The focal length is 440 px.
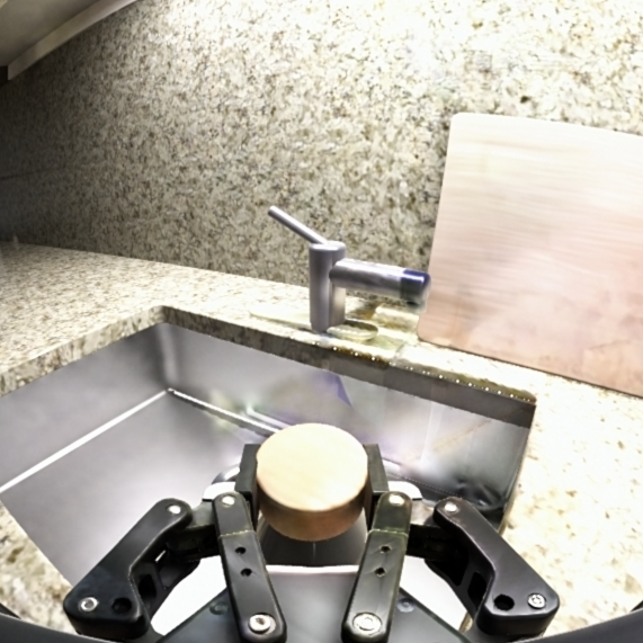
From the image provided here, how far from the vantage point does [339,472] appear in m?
0.166

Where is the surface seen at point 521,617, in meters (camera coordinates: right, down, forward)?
(0.054, 0.076, 0.089)

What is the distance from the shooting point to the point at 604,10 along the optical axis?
1.203ft

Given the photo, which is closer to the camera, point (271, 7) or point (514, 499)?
point (514, 499)

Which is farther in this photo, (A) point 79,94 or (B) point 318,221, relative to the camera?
(A) point 79,94

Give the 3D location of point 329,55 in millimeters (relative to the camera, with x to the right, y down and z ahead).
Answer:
(14, -394, 577)

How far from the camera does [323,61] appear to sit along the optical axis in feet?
1.917

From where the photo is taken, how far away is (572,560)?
22.6 centimetres

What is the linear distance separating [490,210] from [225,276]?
19.46 inches

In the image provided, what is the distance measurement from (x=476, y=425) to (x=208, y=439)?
0.381 meters

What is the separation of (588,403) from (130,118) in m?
0.972

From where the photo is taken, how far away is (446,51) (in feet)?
1.616

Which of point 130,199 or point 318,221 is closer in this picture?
point 318,221

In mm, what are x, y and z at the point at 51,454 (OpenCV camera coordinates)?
(-401, 192, 551)

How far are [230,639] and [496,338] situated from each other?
0.462m

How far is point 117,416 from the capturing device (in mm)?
657

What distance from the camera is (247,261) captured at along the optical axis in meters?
0.789

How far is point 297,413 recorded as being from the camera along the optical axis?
612 millimetres

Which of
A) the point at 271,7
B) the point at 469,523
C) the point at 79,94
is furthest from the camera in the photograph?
the point at 79,94

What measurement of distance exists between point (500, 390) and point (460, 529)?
1.100 ft

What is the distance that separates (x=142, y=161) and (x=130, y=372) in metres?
0.471

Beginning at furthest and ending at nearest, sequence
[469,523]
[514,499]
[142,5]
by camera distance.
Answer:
[142,5] → [514,499] → [469,523]

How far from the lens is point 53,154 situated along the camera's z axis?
104.9 cm
